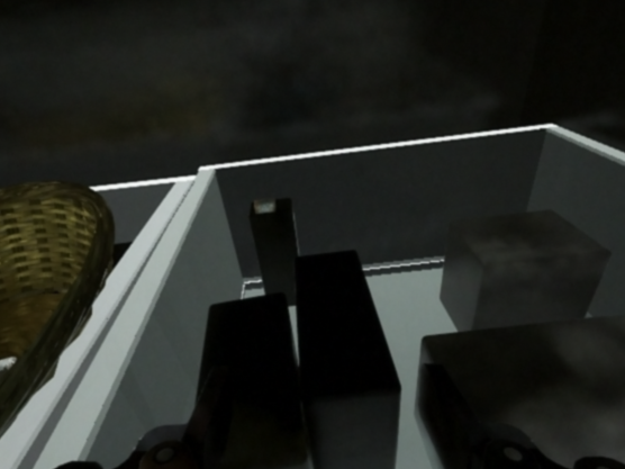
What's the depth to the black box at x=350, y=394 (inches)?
5.4 in.
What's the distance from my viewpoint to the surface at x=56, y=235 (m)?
0.226 m.
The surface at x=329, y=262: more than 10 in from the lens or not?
No.
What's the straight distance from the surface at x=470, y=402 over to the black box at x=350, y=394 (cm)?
5.5 cm.
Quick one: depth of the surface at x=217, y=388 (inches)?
4.5 in.
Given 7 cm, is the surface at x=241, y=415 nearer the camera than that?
No.
